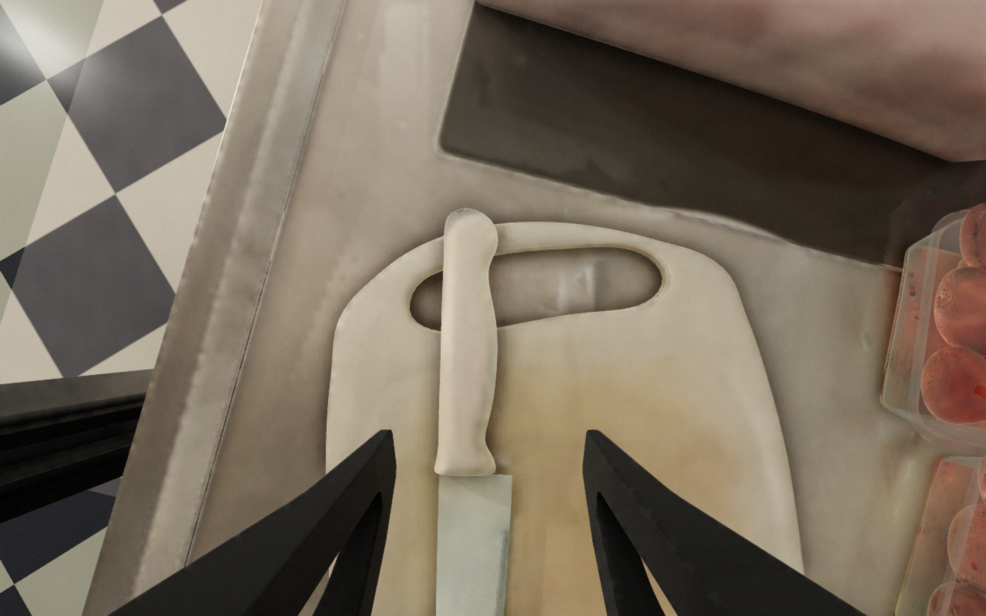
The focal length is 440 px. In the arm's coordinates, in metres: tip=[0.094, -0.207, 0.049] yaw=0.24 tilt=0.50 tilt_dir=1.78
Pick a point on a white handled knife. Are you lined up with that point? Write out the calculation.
White handled knife: at (469, 233)
Where the gripper would land: (487, 399)
Offset right in the picture ≈ -0.008 m
Offset up in the picture ≈ 0.076 m
Picture right, in the arm's axes = (cos(yaw), sin(yaw)) = (cos(0.24), sin(0.24)) = (0.971, 0.238)
Picture up, in the arm's axes = (-sin(yaw), cos(yaw)) = (-0.238, 0.971)
Move = offset right × picture right + offset up × picture up = -0.008 × (0.971, 0.238) + 0.076 × (-0.238, 0.971) = (-0.026, 0.072) m
Goal = tip + move = (0.094, -0.207) + (-0.026, 0.072) = (0.068, -0.135) m
Distance to move = √((-0.026)² + 0.072²) = 0.077 m
Lined up (within 0.02 m)? 0.077 ≥ 0.02, so no
